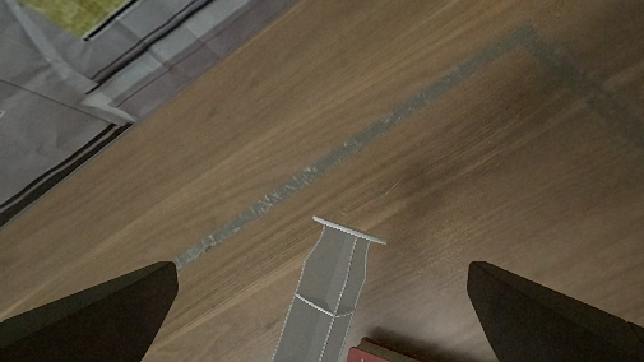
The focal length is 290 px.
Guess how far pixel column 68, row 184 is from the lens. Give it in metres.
0.538 m

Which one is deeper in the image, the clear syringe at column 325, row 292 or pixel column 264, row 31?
Pixel column 264, row 31

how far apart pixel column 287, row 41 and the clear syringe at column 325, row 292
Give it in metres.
0.352 m

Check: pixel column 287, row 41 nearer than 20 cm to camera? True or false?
False

